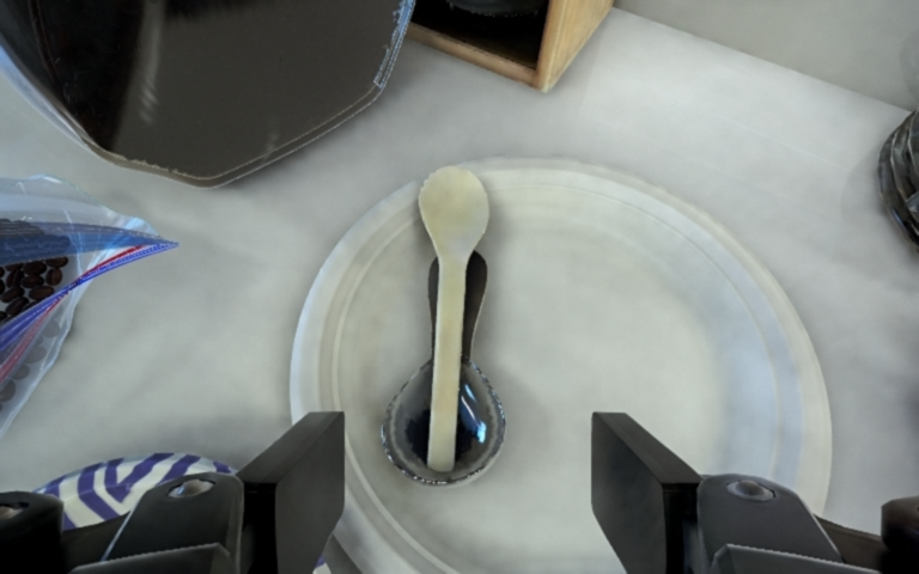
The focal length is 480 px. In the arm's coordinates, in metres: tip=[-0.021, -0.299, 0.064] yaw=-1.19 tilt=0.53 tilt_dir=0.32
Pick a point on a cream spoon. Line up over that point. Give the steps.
Cream spoon: at (463, 223)
Spot straight below the gripper: (454, 500)
Error right in the picture ≈ 0.004 m
Error up in the picture ≈ 0.129 m
Picture right, in the arm's axes = (cos(yaw), sin(yaw)) = (cos(-1.19), sin(-1.19)) = (0.372, -0.928)
Picture up, in the arm's axes = (-sin(yaw), cos(yaw)) = (0.928, 0.372)
Move = error right × picture right + error up × picture up = 0.004 × (0.372, -0.928) + 0.129 × (0.928, 0.372) = (0.121, 0.044) m
Target = tip + move = (-0.021, -0.299) + (0.121, 0.044) = (0.100, -0.255) m
Distance to move = √(0.121² + 0.044²) = 0.129 m
Lined up before the move (within 0.02 m)? 0.129 ≥ 0.02, so no
